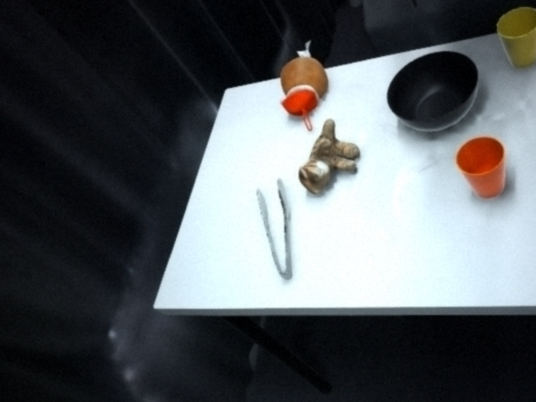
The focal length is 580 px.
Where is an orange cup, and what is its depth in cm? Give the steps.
Pixel: (481, 166)
Edge pixels: (480, 137), (480, 197)
Size in the image = 197 - 137 = 60 px
True size ≈ 10.1 cm
Distance from the camera = focal length * true size / size in the image = 580 * 10.1 / 60 = 97.6 cm
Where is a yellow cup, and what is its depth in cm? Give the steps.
Pixel: (518, 24)
Edge pixels: (518, 8), (518, 68)
Size in the image = 68 - 8 = 60 px
True size ≈ 10.6 cm
Distance from the camera = focal length * true size / size in the image = 580 * 10.6 / 60 = 102.5 cm
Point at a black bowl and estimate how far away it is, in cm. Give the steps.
Pixel: (439, 94)
Edge pixels: (402, 122), (467, 57)
Size in the image = sqrt((467 - 402)^2 + (122 - 57)^2) = 92 px
True size ≈ 17.6 cm
Distance from the camera = focal length * true size / size in the image = 580 * 17.6 / 92 = 111.0 cm
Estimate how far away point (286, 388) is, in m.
1.81
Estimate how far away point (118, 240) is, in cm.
140.6
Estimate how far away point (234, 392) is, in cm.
179.6
